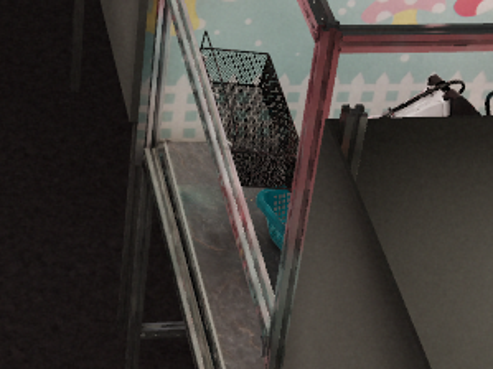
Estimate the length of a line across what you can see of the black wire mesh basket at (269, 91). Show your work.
Physical size ~ 13.6 cm
Opposite edges: (221, 119), (285, 99)
Size in the image = sqrt((285 - 221)**2 + (119 - 99)**2) = 67 px
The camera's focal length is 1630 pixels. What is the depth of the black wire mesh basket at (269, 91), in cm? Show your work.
Distance from the camera = focal length * physical size / size in the image = 1630 * 13.6 / 67 = 330.9 cm
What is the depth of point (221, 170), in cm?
299.6
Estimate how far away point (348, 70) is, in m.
3.803
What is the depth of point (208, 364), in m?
3.260
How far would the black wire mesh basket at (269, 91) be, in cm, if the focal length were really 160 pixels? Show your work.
Distance from the camera = focal length * physical size / size in the image = 160 * 13.6 / 67 = 32.5 cm
